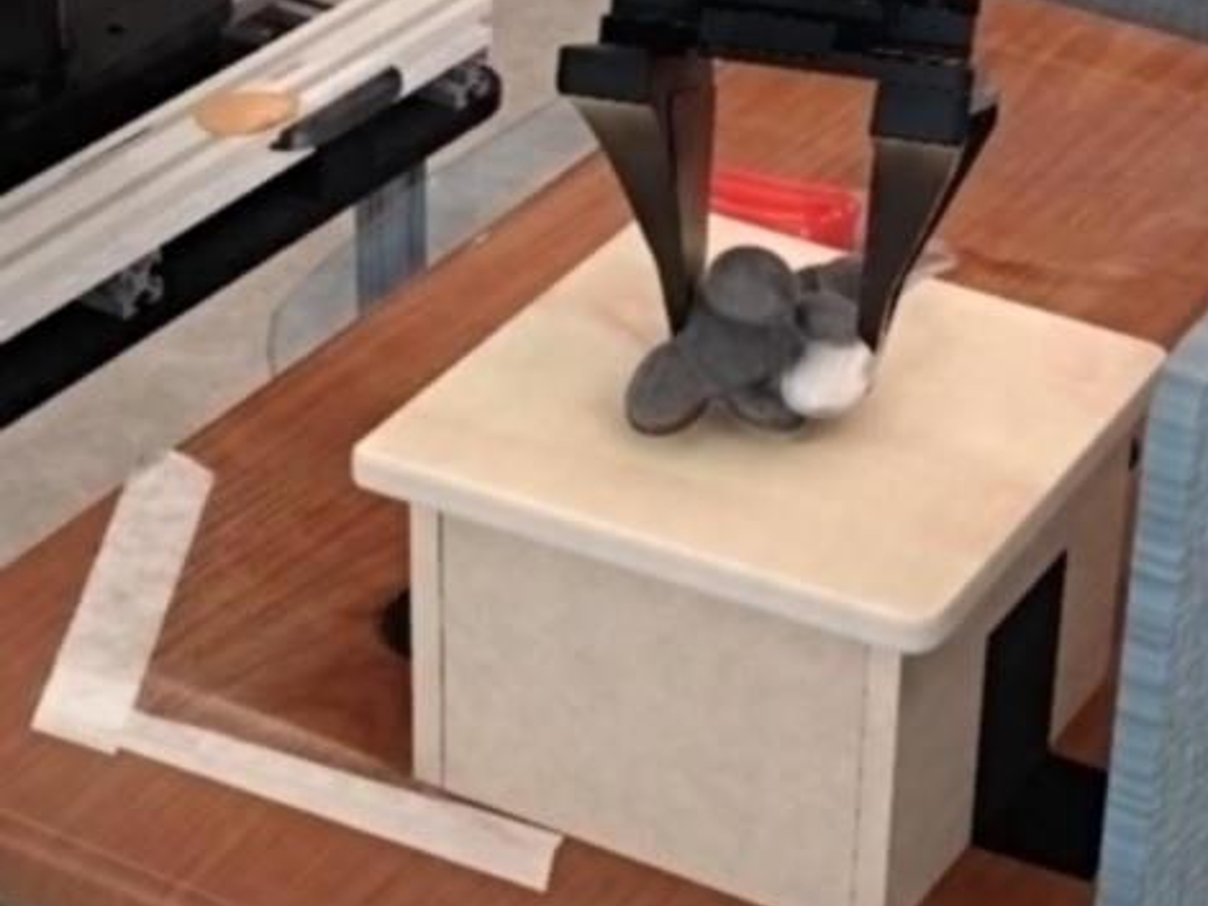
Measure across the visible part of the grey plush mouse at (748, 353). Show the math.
True size ≈ 4.5 cm
Edges: (741, 244), (754, 430)
Apparent size = sqrt((754 - 741)^2 + (430 - 244)^2) = 186 px
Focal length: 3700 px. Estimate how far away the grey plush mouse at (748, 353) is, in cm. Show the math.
Distance = focal length * true size / apparent size = 3700 * 4.5 / 186 = 89.5 cm
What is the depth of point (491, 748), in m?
0.925
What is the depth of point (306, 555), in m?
1.026
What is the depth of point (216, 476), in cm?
105.8
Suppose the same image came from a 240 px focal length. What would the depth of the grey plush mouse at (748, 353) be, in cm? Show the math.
Distance = focal length * true size / apparent size = 240 * 4.5 / 186 = 5.8 cm
